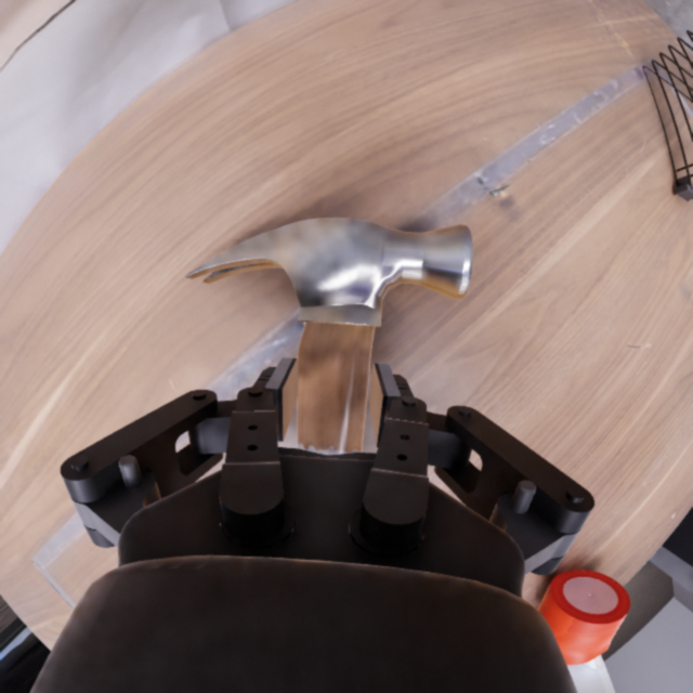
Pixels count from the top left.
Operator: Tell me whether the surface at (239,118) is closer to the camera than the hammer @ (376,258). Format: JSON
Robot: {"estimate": false}
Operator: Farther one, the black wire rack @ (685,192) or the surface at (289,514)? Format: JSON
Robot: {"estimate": "black wire rack @ (685,192)"}
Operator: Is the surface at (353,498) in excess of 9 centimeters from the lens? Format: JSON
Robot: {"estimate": false}
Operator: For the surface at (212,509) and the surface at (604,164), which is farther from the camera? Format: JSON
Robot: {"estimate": "surface at (604,164)"}
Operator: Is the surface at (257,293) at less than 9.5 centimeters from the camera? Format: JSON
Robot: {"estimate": false}
